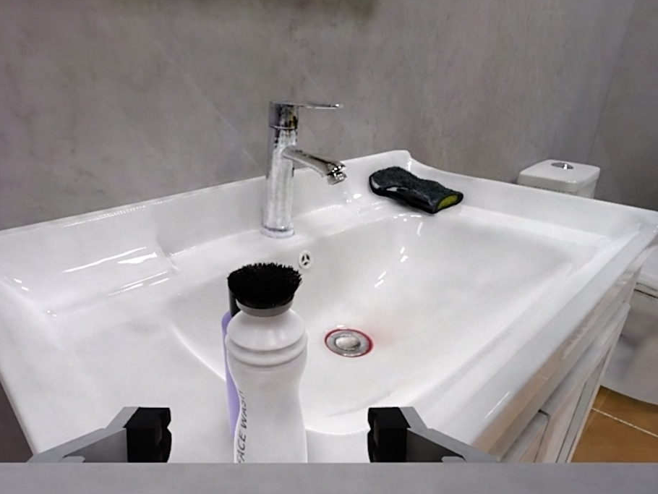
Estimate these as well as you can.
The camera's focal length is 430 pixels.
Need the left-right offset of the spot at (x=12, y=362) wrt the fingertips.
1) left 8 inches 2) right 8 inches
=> 1
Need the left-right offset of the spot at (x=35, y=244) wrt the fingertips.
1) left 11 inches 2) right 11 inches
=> 1
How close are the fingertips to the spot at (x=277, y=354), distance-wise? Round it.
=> 2 inches
